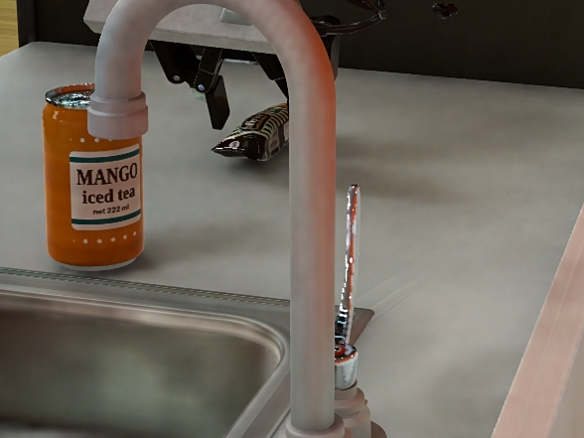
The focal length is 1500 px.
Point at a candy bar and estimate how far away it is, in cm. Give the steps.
Pixel: (250, 139)
Opposite edges: (243, 121), (273, 155)
Size in pixels = √((273 − 243)² + (155 − 121)²) = 45 px
Physical size ≈ 3.3 cm
Distance from the camera = focal length × physical size ÷ size in pixels = 1500 × 3.3 ÷ 45 = 110.0 cm
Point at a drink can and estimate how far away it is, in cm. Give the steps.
Pixel: (92, 189)
Opposite edges: (44, 179), (142, 175)
Size in pixels = √((142 − 44)² + (179 − 175)²) = 98 px
Physical size ≈ 5.7 cm
Distance from the camera = focal length × physical size ÷ size in pixels = 1500 × 5.7 ÷ 98 = 87.2 cm
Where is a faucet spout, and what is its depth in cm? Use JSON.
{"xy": [311, 231], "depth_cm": 57.9}
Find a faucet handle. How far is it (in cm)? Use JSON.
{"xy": [349, 368], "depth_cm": 65.6}
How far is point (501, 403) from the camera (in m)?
0.761
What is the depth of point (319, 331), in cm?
59.3
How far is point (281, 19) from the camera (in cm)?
55.8
